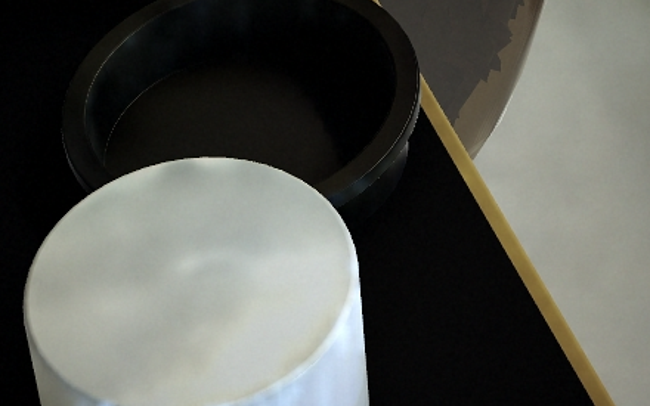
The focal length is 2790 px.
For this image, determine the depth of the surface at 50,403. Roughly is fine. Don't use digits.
forty-nine centimetres
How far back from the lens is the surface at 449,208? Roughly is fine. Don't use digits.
fifty-five centimetres
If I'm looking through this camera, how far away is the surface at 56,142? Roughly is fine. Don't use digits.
fifty-eight centimetres
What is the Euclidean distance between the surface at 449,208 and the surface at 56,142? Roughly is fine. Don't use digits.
eight centimetres
